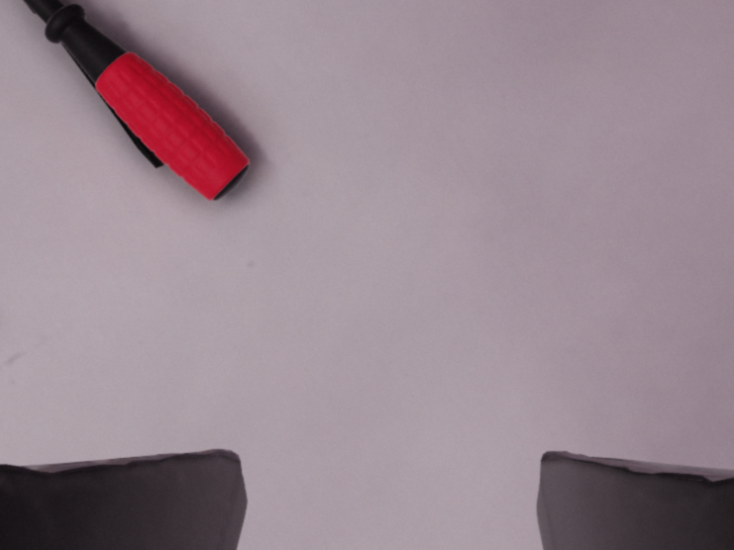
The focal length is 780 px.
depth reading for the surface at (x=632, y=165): 0.335 m
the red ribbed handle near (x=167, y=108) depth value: 0.273 m
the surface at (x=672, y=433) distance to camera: 0.328 m
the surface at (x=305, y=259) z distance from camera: 0.302 m
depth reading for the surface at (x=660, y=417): 0.327 m
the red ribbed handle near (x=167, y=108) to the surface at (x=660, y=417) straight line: 0.233 m
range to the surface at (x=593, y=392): 0.322 m
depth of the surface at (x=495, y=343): 0.315 m
